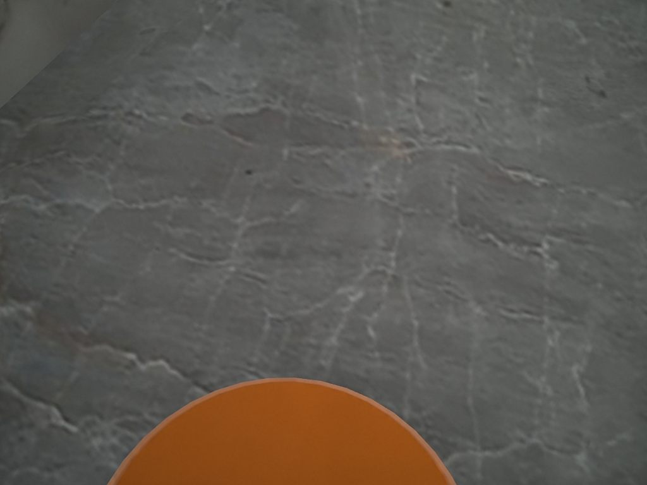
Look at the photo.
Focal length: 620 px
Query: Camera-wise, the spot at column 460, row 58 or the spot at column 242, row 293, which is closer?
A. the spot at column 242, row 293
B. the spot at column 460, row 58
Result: A
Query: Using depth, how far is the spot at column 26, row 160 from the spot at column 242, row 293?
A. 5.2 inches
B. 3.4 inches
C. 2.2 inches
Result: B
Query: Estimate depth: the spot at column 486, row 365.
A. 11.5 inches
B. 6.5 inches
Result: B
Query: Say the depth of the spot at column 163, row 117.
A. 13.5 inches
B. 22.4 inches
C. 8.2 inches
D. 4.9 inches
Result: C
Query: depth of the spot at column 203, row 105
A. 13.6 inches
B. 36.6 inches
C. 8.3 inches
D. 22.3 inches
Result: C
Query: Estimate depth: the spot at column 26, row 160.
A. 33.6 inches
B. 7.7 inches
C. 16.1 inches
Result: B
